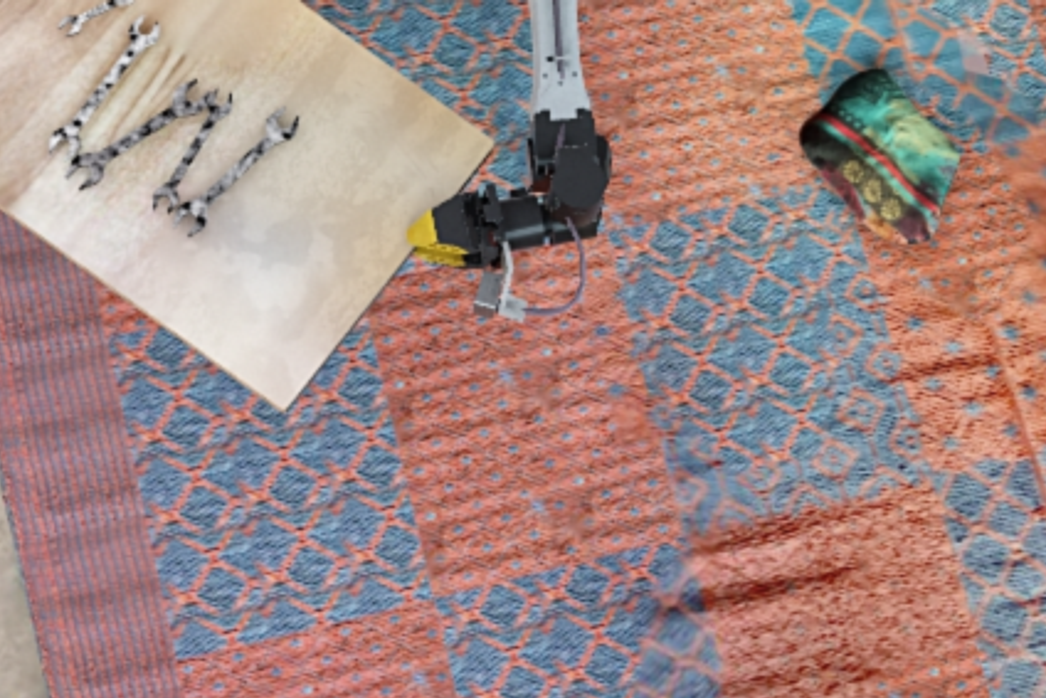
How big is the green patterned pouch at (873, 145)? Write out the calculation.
Physical size ≈ 21.1 cm
Opposite edges: (830, 98), (939, 217)
Size in pixels = √((939 - 830)² + (217 - 98)²) = 161 px
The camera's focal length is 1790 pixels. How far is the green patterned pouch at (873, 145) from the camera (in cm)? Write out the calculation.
Distance = focal length · physical size / size in pixels = 1790 · 21.1 / 161 = 234.6 cm
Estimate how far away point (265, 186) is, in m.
1.886
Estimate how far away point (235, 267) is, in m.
1.862
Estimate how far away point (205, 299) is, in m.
1.850
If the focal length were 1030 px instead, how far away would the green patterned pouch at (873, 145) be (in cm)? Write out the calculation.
Distance = focal length · physical size / size in pixels = 1030 · 21.1 / 161 = 135.0 cm
